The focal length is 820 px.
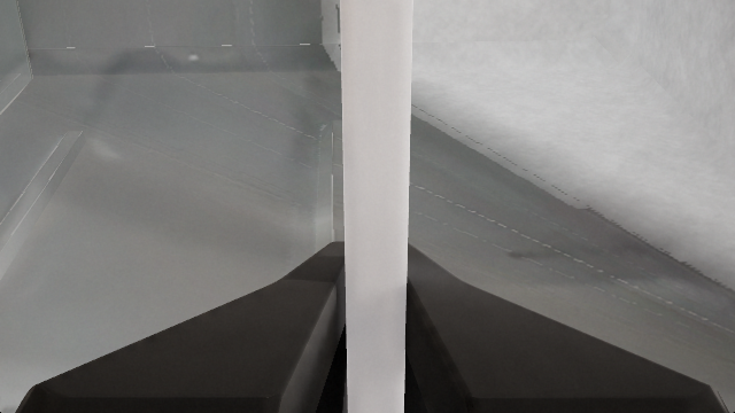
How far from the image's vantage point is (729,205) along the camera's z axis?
0.426 m

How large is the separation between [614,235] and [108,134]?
0.307 meters

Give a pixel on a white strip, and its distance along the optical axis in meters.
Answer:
[374, 64], 0.085 meters

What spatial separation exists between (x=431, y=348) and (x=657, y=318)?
0.954 ft

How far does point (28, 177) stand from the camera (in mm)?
457

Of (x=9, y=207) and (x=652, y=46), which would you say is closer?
(x=9, y=207)

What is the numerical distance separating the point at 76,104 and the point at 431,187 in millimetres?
260

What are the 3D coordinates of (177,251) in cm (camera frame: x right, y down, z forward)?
(-9.0, 2.1, 38.8)

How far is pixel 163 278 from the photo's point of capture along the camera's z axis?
0.368 m

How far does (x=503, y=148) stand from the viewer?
48.9 cm

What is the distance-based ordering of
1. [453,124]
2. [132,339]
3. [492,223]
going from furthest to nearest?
[453,124] → [492,223] → [132,339]

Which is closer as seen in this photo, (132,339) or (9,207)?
(132,339)

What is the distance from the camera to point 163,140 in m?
0.500

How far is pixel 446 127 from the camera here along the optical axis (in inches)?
20.32

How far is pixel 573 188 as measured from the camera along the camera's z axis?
44.4cm

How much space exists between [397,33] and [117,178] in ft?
1.306

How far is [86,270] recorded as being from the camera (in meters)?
0.374

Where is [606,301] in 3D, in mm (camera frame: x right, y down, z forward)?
(103, 41, 352)
